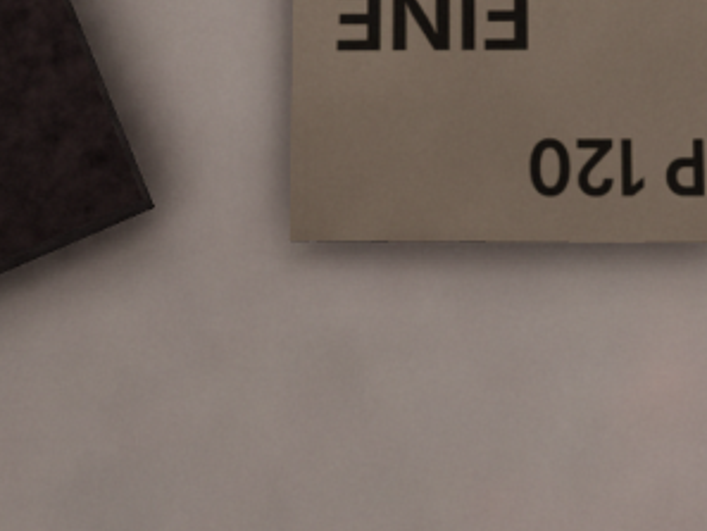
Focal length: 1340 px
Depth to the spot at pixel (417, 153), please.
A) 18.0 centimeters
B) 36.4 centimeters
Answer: A)
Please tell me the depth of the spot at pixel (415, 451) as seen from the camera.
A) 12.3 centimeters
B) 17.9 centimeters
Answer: B)
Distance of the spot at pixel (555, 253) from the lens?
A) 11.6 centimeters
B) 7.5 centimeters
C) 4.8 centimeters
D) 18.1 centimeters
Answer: D)
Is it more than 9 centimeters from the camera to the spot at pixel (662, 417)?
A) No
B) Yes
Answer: B)
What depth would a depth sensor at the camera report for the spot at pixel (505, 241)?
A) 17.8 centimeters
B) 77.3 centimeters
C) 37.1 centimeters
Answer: A)
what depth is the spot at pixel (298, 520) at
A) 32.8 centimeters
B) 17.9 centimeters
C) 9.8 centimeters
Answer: B)
